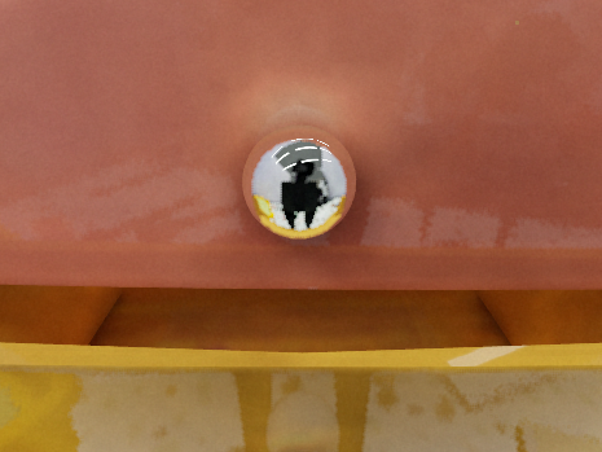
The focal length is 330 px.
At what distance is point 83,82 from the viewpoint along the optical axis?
5.8cm

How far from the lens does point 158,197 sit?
7.1 cm

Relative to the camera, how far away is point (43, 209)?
0.238ft

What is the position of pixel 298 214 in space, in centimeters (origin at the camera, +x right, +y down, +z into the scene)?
(-0.1, -0.2, 5.2)

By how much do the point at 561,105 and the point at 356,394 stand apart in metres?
0.070

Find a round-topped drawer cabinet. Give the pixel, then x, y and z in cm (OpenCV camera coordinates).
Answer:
(548, 146), at (4.9, -1.6, 6.5)

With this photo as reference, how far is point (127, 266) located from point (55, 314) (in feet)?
0.288

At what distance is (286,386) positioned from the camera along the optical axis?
0.232 feet

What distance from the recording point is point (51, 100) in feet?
0.197

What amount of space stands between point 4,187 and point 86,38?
40 mm

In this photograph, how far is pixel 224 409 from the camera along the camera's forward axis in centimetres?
7.5

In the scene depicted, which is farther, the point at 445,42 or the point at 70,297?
the point at 70,297

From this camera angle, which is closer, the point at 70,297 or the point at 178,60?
the point at 178,60

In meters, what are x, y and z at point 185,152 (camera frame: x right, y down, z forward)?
(-0.024, -0.015, 0.065)

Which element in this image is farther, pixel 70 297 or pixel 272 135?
pixel 70 297

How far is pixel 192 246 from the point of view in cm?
7.8

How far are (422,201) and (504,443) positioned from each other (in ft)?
0.213

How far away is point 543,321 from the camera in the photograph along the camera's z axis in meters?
0.144
